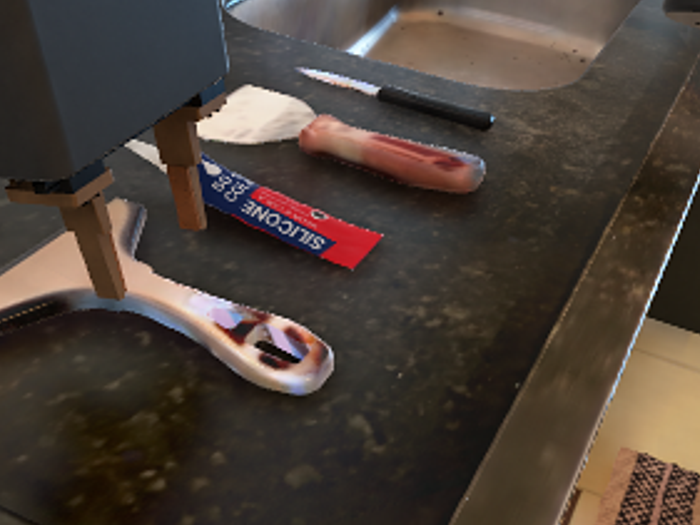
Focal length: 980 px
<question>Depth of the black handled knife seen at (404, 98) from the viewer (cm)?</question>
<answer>approximately 74.4 cm</answer>
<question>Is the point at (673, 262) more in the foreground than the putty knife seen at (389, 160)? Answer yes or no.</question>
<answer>no</answer>
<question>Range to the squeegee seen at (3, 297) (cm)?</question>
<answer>approximately 47.8 cm</answer>
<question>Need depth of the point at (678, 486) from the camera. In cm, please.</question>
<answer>approximately 170.3 cm</answer>
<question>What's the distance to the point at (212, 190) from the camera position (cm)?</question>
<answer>approximately 58.2 cm</answer>
